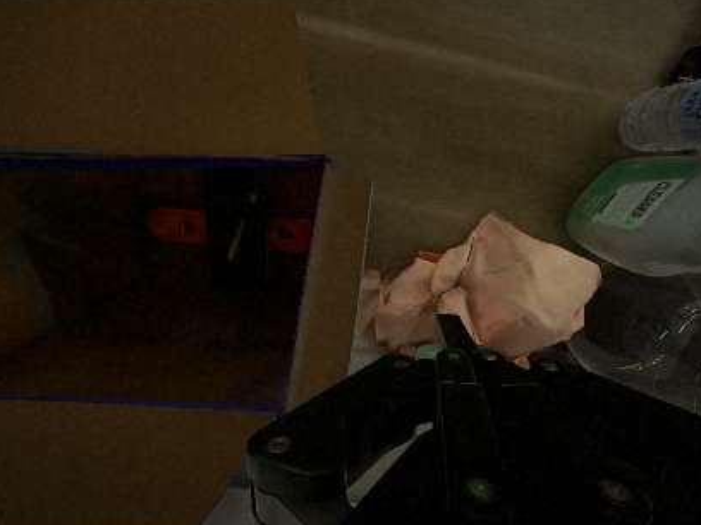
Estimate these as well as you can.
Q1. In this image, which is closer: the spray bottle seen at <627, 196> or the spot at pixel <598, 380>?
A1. the spot at pixel <598, 380>

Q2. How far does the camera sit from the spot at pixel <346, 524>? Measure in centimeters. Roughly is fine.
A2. about 7 cm

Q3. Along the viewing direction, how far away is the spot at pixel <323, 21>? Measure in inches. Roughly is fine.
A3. about 15 in

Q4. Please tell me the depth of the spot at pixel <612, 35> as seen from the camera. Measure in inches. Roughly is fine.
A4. about 14 in

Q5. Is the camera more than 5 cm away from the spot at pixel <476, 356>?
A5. yes

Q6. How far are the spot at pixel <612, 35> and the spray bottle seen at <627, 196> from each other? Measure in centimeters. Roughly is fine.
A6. about 18 cm

